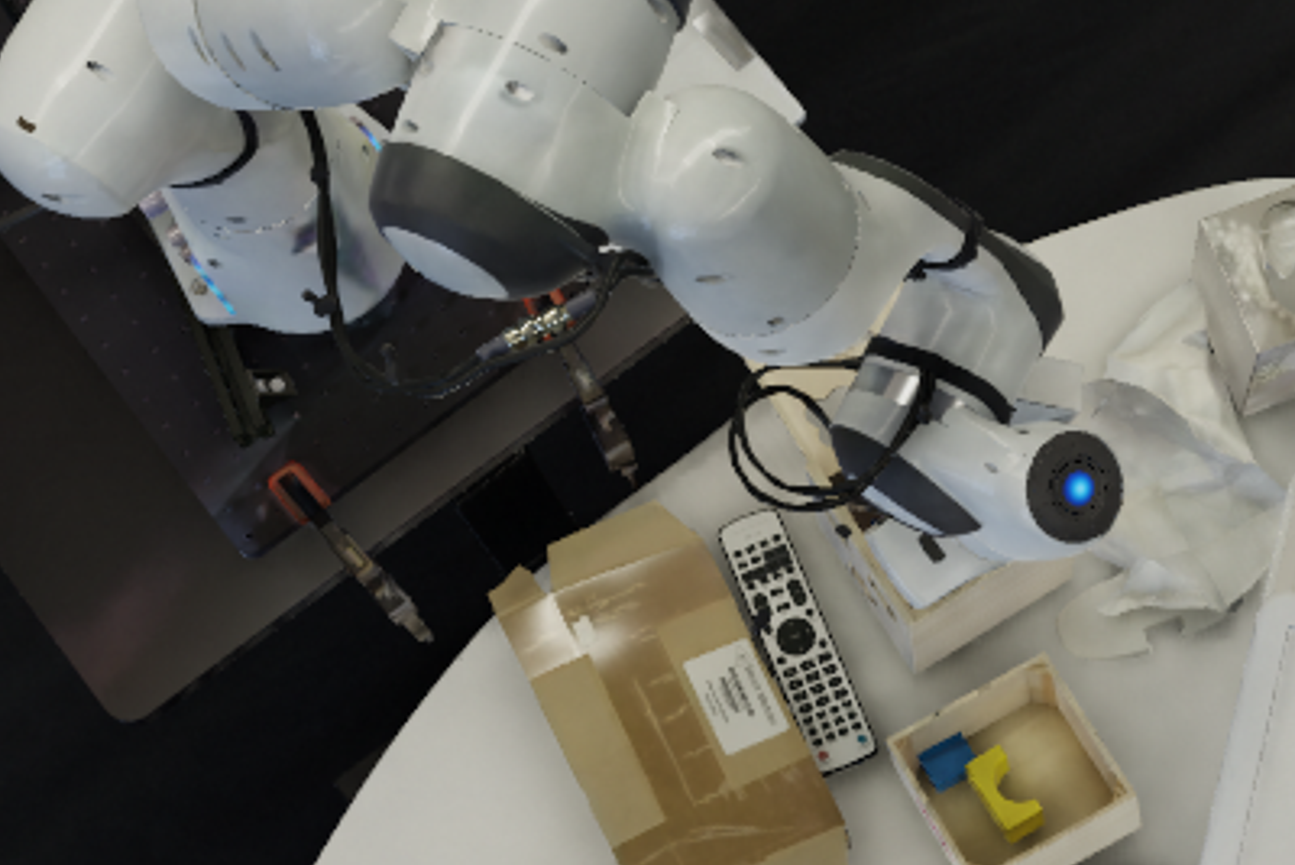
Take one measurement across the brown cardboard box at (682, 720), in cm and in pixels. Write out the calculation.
Physical size ≈ 15.9 cm
Endpoints: (573, 772), (773, 678)
Size in pixels = sqrt((773 - 573)^2 + (772 - 678)^2) = 221 px
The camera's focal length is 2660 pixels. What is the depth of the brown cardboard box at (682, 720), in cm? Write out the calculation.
Depth = focal length * physical size / size in pixels = 2660 * 15.9 / 221 = 191.4 cm
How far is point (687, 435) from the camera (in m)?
2.801
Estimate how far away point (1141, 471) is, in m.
1.975
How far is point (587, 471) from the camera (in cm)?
279.5
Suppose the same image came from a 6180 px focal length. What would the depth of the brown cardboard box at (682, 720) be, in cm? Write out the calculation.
Depth = focal length * physical size / size in pixels = 6180 * 15.9 / 221 = 444.6 cm
